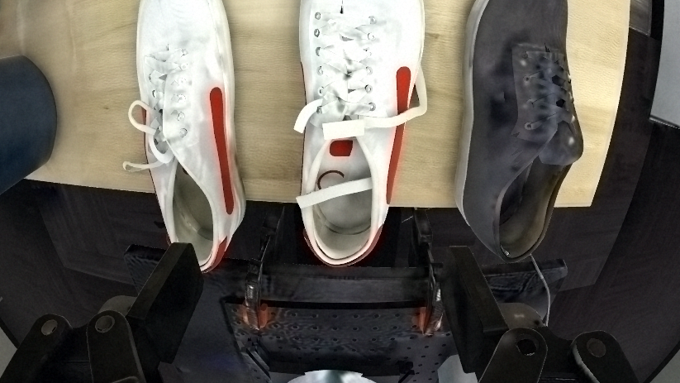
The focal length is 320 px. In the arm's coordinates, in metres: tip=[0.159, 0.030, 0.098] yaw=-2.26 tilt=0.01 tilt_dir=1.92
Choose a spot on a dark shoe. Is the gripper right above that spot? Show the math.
Dark shoe: pixel (539, 121)
Spot straight below the gripper: (334, 138)
Error right in the picture: about 0.134 m
Error up in the picture: about 0.031 m
Picture right, in the arm's axes = (cos(yaw), sin(yaw)) = (cos(-2.26), sin(-2.26)) = (-0.636, -0.772)
Picture up, in the arm's axes = (-sin(yaw), cos(yaw)) = (0.772, -0.636)
Move = error right * picture right + error up * picture up = 0.134 * (-0.636, -0.772) + 0.031 * (0.772, -0.636) = (-0.061, -0.123) m
New position = tip + move = (0.159, 0.030) + (-0.061, -0.123) = (0.098, -0.093) m
Distance to move = sqrt((-0.061)^2 + (-0.123)^2) = 0.137 m
Lined up (within 0.02 m)? 0.137 >= 0.02, so no
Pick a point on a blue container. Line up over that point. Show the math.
Blue container: pixel (7, 96)
Spot straight below the gripper: (334, 138)
Error right in the picture: about -0.309 m
Error up in the picture: about 0.065 m
Picture right, in the arm's axes = (cos(yaw), sin(yaw)) = (cos(-2.26), sin(-2.26)) = (-0.636, -0.772)
Picture up, in the arm's axes = (-sin(yaw), cos(yaw)) = (0.772, -0.636)
Move = error right * picture right + error up * picture up = -0.309 * (-0.636, -0.772) + 0.065 * (0.772, -0.636) = (0.247, 0.197) m
New position = tip + move = (0.159, 0.030) + (0.247, 0.197) = (0.406, 0.227) m
Distance to move = sqrt(0.247^2 + 0.197^2) = 0.316 m
Lined up to begin with (within 0.02 m)? 0.316 >= 0.02, so no
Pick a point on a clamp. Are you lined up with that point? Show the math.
Clamp: pixel (425, 238)
Spot straight below the gripper: (334, 138)
Error right in the picture: about 0.104 m
Error up in the picture: about -0.150 m
Picture right, in the arm's axes = (cos(yaw), sin(yaw)) = (cos(-2.26), sin(-2.26)) = (-0.636, -0.772)
Picture up, in the arm's axes = (-sin(yaw), cos(yaw)) = (0.772, -0.636)
Move = error right * picture right + error up * picture up = 0.104 * (-0.636, -0.772) + (-0.150) * (0.772, -0.636) = (-0.182, 0.015) m
New position = tip + move = (0.159, 0.030) + (-0.182, 0.015) = (-0.023, 0.045) m
Distance to move = sqrt((-0.182)^2 + 0.015^2) = 0.183 m
Lined up (within 0.02 m)? 0.183 >= 0.02, so no
